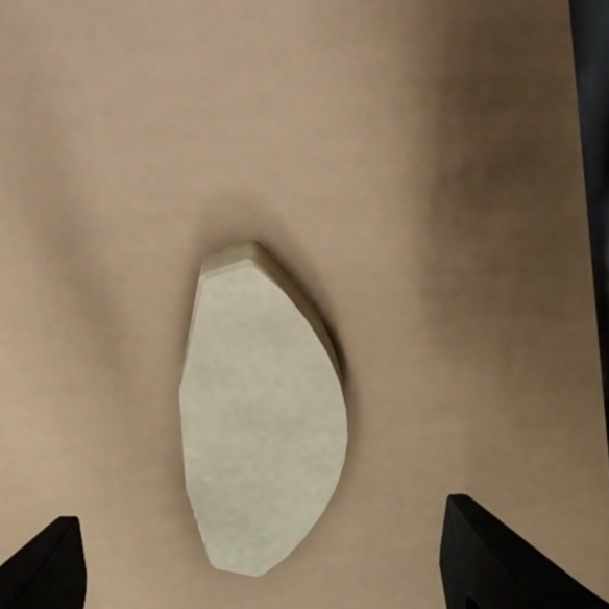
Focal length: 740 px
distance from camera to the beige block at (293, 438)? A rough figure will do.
I'd estimate 14 cm.
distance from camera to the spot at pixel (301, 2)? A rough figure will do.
I'd estimate 12 cm.
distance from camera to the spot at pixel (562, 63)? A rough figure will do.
I'd estimate 12 cm.
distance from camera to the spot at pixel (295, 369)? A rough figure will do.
I'd estimate 13 cm.
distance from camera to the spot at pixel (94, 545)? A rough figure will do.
I'd estimate 16 cm.
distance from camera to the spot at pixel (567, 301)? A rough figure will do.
I'd estimate 14 cm.
